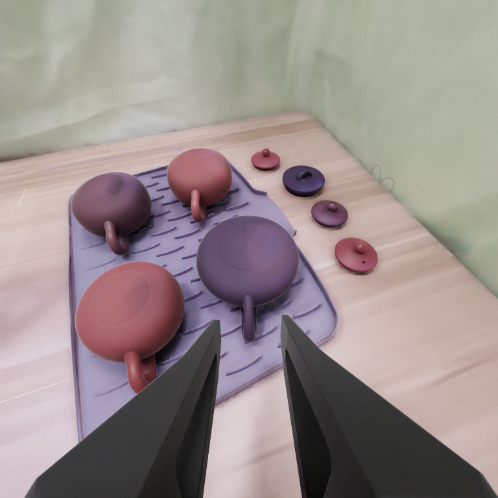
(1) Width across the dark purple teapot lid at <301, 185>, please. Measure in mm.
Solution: roughly 58 millimeters
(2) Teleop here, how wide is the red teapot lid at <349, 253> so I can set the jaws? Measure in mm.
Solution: roughly 45 millimeters
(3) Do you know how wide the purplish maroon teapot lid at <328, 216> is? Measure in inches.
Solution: roughly 1.8 inches
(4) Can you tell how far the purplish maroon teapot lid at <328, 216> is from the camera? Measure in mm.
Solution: roughly 284 millimeters
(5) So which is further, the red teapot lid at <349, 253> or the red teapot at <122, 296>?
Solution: the red teapot lid
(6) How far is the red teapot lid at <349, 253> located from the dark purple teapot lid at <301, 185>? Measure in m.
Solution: roughly 0.119 meters
